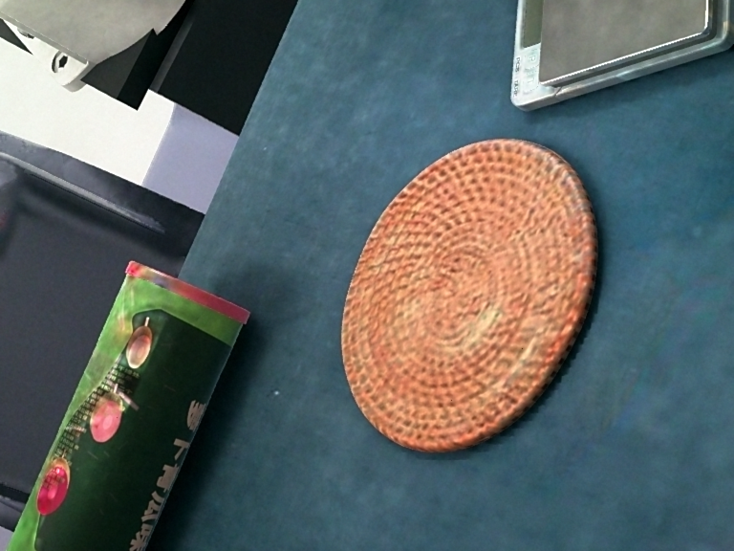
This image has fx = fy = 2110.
Depth estimate for the woven round coaster @ (445, 253), please.
a) 17.2 inches
b) 26.6 inches
c) 41.1 inches
d) 11.1 inches
c)
How far is the green cylindrical can @ (132, 360) from me, looking through this camera?
a) 83.2 inches
b) 43.2 inches
c) 11.6 inches
d) 22.4 inches
b)
In three-dimensional space, how far apart are the green cylindrical can @ (132, 360) and the woven round coaster @ (445, 253)?
a) 7.0 inches
b) 3.5 inches
a)
